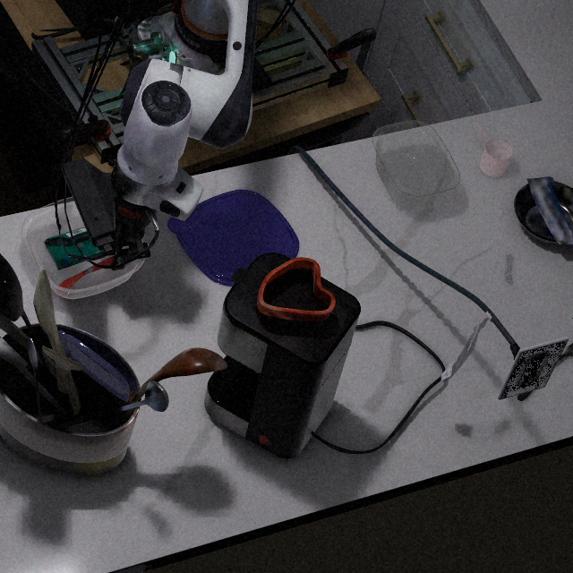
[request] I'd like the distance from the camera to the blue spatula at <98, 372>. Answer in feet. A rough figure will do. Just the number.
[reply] 8
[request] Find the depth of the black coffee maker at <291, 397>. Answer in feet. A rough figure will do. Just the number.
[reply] 8
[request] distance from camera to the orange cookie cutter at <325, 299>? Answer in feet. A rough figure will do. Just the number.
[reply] 8
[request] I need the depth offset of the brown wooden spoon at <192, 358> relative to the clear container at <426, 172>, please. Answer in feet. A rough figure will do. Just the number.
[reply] -2
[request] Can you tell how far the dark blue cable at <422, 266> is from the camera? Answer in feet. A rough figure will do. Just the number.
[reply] 9
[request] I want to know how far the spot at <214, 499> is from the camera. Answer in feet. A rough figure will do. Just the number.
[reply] 8
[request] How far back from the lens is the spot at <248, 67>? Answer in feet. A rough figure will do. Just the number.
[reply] 8
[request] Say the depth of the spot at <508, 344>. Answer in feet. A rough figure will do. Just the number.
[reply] 9
